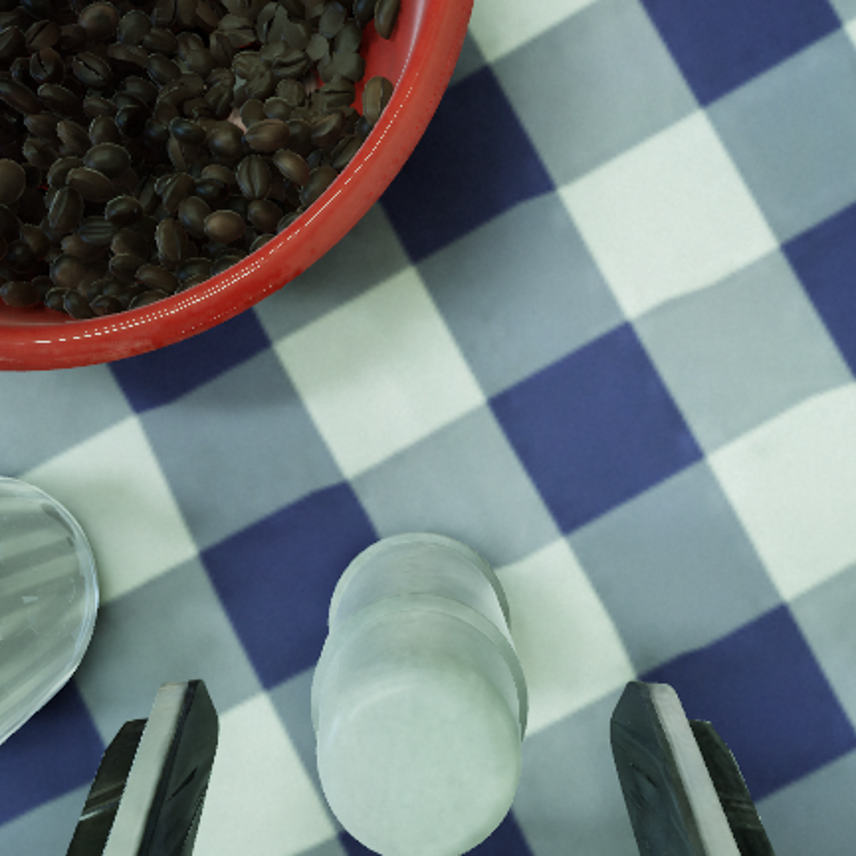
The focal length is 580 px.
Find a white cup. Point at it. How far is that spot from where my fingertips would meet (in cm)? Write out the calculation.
Where the fingertips would meet: pixel (415, 649), depth ≈ 11.6 cm
White cup: pixel (421, 696), depth ≈ 8.1 cm
Ahead = object depth - fingertip depth = 8.1 - 11.6 = -3.5 cm
Right of the fingertips ≈ 0.0 cm
Down from the fingertips ≈ -0.7 cm
Total distance = √(ahead² + right² + down²) = √((-3.5)² + 0.0² + (-0.7)²) = 3.6 cm
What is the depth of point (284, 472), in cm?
15.4
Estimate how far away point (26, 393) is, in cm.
15.7
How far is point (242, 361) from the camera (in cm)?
15.6
